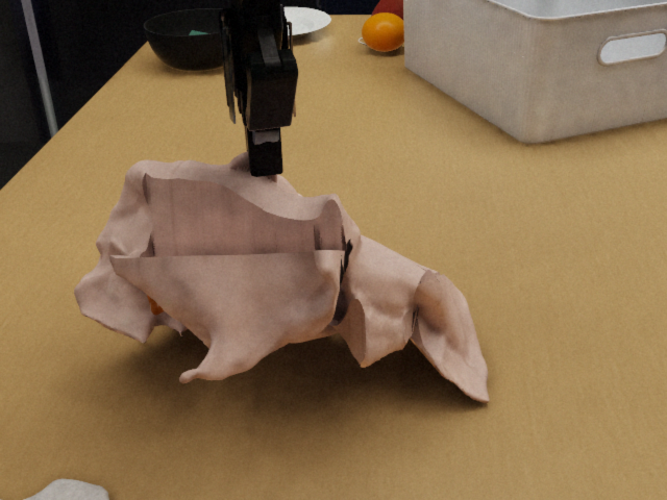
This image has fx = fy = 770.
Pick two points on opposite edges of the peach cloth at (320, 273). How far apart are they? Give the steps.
Physical span: about 23.6 cm
Opposite edges: (99, 259), (452, 282)
Apparent span = sqrt((452 - 99)^2 + (282 - 259)^2) = 354 px
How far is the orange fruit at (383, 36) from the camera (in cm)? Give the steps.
Physical span: about 6.4 cm
Opposite edges: (383, 12), (383, 51)
Apparent span = 51 - 12 = 39 px
Depth = focal length * physical span / apparent span = 770 * 6.4 / 39 = 126.4 cm
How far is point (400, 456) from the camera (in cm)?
51.8
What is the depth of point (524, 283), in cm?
69.3
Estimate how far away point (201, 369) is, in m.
0.441
